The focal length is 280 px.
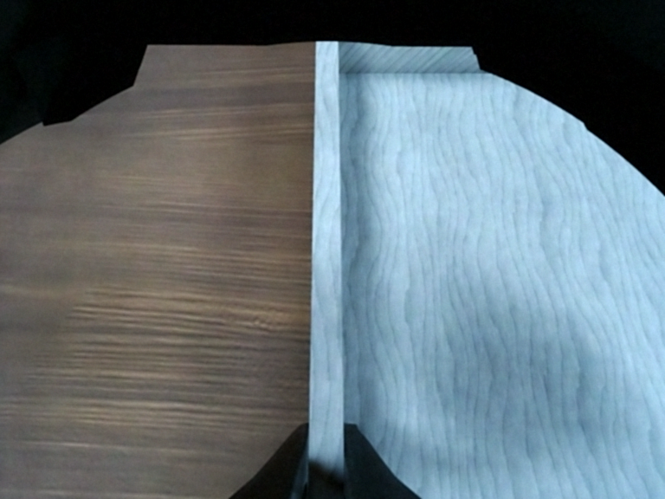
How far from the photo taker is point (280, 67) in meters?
0.17

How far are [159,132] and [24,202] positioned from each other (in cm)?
8.0

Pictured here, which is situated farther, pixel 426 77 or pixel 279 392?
pixel 426 77

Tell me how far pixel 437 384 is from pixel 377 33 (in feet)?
0.36

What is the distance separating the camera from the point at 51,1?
0.039 ft

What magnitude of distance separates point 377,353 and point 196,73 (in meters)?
0.19

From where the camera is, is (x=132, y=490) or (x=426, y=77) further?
(x=426, y=77)

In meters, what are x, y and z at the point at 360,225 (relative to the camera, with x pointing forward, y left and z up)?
(0.118, -0.012, 0.010)

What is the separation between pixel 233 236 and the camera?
0.14m

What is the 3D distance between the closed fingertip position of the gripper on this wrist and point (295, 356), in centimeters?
4.0

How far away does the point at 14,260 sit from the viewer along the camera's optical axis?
0.14m

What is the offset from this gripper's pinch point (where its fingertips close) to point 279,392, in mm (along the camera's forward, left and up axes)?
(32, 21, -1)

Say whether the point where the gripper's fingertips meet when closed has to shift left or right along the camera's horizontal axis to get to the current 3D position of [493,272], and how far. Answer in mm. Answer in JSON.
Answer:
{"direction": "right", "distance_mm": 66}

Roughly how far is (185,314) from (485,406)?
0.13m

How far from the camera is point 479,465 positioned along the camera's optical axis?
9.2 cm

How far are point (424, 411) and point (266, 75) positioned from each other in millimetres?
190

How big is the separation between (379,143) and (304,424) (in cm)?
11.7

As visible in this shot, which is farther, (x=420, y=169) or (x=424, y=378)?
(x=420, y=169)

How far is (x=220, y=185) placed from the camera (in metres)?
0.15

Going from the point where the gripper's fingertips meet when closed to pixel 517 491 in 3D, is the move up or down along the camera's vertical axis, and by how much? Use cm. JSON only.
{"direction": "down", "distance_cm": 1.9}

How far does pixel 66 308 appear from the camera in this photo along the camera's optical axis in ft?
0.43

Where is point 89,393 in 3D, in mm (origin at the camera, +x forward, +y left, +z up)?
(120, 105, -62)

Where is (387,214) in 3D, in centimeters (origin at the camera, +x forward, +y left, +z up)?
(12.0, -2.4, 1.5)

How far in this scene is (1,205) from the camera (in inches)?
5.95

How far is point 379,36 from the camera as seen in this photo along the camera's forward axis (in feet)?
0.05
